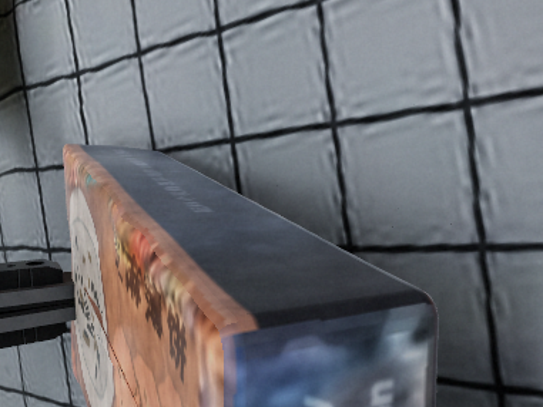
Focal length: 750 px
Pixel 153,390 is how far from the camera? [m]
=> Approx. 0.16m
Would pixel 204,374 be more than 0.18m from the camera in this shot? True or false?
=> False
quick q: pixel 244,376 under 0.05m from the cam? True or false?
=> False
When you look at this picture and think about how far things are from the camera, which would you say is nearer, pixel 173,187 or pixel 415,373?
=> Pixel 415,373
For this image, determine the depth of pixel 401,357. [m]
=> Approx. 0.12m
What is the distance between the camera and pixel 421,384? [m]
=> Approx. 0.12m
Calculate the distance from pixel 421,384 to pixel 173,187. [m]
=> Approx. 0.11m
